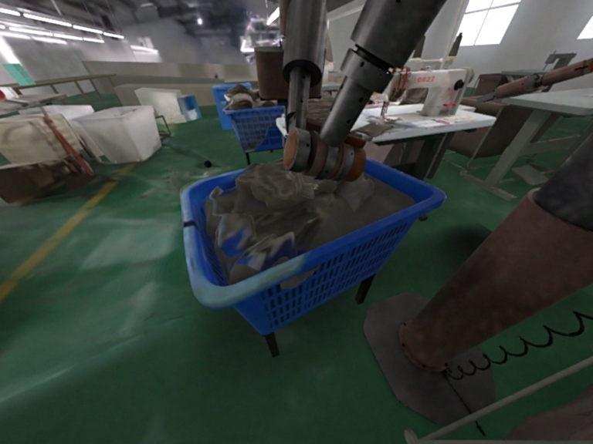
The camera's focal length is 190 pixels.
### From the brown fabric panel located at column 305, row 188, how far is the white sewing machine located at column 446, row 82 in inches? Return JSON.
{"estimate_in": 43.6}

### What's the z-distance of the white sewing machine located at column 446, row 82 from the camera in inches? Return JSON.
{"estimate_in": 39.9}

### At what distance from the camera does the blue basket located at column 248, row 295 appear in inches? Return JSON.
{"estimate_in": 13.7}

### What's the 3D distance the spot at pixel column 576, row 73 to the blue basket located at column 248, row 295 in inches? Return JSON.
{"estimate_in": 46.2}

